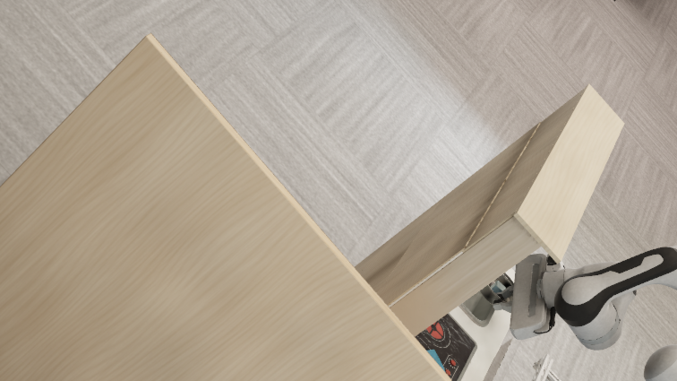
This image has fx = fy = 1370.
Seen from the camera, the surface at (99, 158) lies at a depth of 8 feet.
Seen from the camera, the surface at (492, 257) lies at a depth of 8 feet.
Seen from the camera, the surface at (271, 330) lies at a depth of 8 feet.
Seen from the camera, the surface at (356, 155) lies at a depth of 14 feet.
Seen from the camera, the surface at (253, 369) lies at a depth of 8 feet.
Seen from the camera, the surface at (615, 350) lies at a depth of 15 feet.
